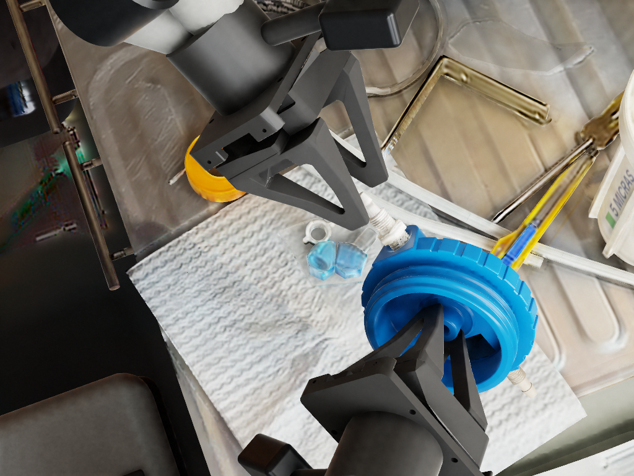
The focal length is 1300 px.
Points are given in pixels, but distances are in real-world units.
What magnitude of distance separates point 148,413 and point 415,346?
984 millimetres

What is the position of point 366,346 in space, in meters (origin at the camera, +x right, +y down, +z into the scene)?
(0.035, 0.077, 0.928)

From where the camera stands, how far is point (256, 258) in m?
0.951

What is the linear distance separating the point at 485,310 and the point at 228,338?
0.806ft

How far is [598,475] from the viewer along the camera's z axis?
1.048 m

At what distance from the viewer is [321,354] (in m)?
0.926

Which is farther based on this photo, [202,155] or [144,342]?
[144,342]

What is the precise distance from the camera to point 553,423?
35.77 inches

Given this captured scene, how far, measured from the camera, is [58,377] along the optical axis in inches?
73.47

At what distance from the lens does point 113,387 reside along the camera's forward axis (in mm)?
1663

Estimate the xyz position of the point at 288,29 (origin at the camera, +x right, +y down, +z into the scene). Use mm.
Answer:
(-15, -111, 694)

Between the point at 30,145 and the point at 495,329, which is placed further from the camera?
the point at 30,145

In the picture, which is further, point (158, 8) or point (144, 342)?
point (144, 342)

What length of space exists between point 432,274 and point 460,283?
1.9 cm

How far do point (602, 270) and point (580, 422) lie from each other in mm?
140

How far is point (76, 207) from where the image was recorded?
76.94 inches

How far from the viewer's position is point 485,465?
0.903 m
